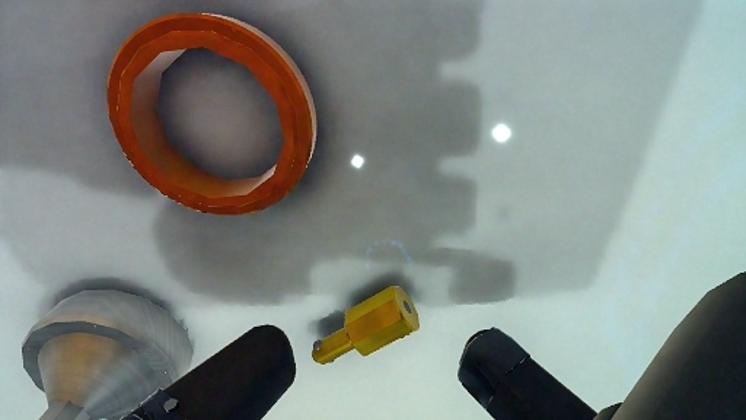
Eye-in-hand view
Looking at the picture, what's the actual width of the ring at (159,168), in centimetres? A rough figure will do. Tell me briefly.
4 cm or so.

